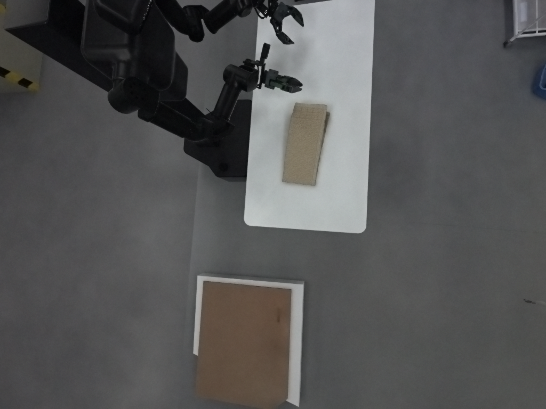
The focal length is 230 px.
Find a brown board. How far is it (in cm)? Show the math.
Position in the image: (251, 367)
Edge pixels: (240, 404), (249, 284)
Size in pixels = sqrt((249 - 240)^2 + (404 - 284)^2) = 120 px
True size: about 92.3 cm
Distance = focal length * true size / size in pixels = 230 * 92.3 / 120 = 176.9 cm
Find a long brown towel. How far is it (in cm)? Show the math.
Position in the image: (302, 118)
Edge pixels: (296, 183), (312, 103)
Size in pixels = sqrt((312 - 296)^2 + (183 - 103)^2) = 82 px
True size: about 39.2 cm
Distance = focal length * true size / size in pixels = 230 * 39.2 / 82 = 110.0 cm
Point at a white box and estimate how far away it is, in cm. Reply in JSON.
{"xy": [299, 287], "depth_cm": 175.8}
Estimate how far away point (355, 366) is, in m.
1.740
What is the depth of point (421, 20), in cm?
182.6
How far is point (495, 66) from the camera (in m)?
1.697
